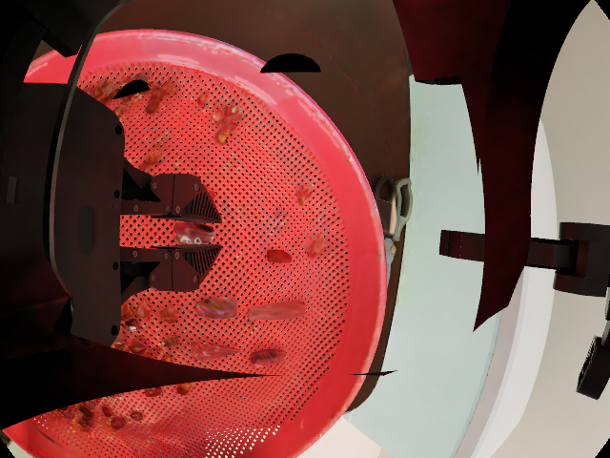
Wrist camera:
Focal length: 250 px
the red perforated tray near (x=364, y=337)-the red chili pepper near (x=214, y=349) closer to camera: the red chili pepper
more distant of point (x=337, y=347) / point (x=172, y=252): point (x=337, y=347)
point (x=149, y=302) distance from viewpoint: 20.9 centimeters
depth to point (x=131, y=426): 18.0 centimeters
